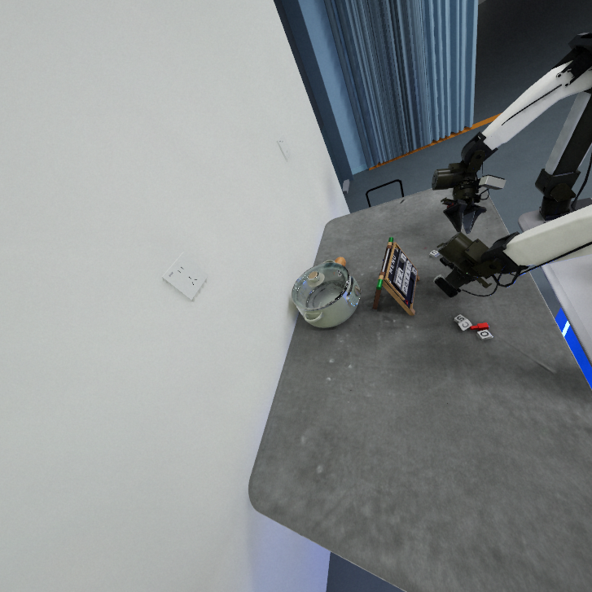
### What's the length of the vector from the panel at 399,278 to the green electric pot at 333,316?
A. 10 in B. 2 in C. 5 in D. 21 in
A. 10 in

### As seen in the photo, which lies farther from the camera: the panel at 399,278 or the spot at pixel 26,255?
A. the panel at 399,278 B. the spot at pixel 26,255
A. the panel at 399,278

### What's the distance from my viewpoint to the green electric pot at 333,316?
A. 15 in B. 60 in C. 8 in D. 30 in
D. 30 in

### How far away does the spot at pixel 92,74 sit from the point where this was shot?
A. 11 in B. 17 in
B. 17 in

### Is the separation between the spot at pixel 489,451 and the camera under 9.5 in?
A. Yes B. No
B. No

